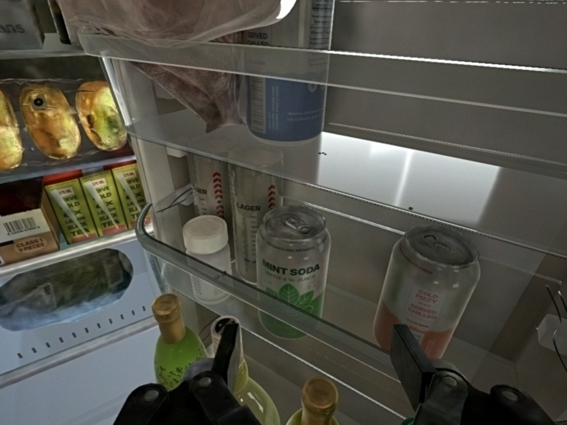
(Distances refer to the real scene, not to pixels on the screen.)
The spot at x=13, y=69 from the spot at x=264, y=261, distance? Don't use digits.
eighty-seven centimetres
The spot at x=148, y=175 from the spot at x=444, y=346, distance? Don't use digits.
thirty-three centimetres
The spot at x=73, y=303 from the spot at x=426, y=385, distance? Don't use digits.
seventy-two centimetres
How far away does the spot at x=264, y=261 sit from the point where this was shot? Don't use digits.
twenty-six centimetres
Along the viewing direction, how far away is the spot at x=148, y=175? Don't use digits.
thirty-four centimetres
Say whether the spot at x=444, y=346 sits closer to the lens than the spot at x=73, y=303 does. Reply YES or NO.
YES
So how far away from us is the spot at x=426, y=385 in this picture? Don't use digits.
thirteen centimetres
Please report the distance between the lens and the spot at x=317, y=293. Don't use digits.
twenty-eight centimetres
